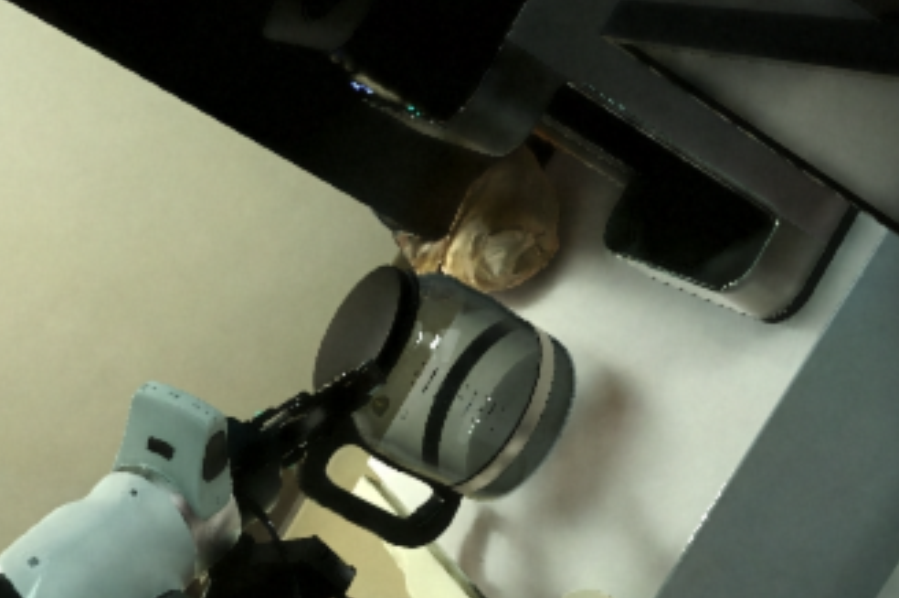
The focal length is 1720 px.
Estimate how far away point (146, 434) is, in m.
1.10
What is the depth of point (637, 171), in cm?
125.7
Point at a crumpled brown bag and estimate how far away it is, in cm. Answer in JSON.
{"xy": [524, 218], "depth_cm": 142.6}
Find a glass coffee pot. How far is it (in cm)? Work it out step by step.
Pixel: (470, 379)
Opposite edges: (365, 529), (490, 296)
Apparent size = √((490 − 365)² + (529 − 296)²) = 264 px
Physical size ≈ 19.9 cm
Depth = focal length × physical size / apparent size = 1720 × 19.9 / 264 = 129.7 cm
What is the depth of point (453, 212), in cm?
153.6
